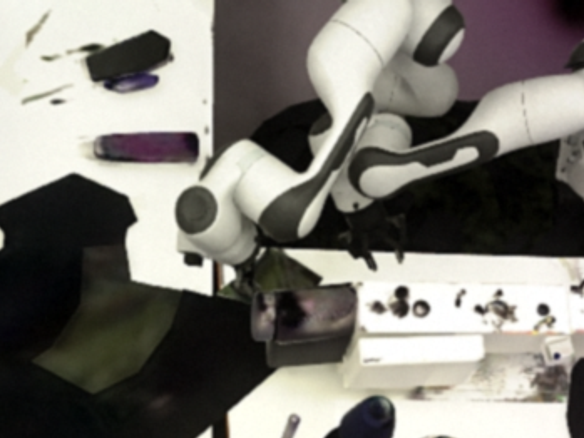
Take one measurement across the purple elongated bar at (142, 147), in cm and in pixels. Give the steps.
Physical span ≈ 23.0 cm
Edge pixels: (94, 147), (198, 147)
Span in the image = 198 - 94 = 104 px
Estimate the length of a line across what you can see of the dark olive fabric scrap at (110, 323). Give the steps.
Physical span ≈ 26.2 cm
Edge pixels: (81, 387), (131, 279)
Span in the image = √((131 - 81)² + (387 - 279)²) = 119 px
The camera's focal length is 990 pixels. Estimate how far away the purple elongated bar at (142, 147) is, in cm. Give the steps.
Depth = focal length × physical span / span in the image = 990 × 23.0 / 104 = 218.9 cm
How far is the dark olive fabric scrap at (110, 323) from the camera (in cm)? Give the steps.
Depth = focal length × physical span / span in the image = 990 × 26.2 / 119 = 218.0 cm
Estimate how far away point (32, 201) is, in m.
2.161
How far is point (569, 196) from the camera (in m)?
2.259
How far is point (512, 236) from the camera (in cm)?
261.9
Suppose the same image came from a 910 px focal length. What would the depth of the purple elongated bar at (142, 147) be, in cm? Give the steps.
Depth = focal length × physical span / span in the image = 910 × 23.0 / 104 = 201.2 cm
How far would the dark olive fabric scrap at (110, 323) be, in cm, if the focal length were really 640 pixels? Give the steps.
Depth = focal length × physical span / span in the image = 640 × 26.2 / 119 = 140.9 cm
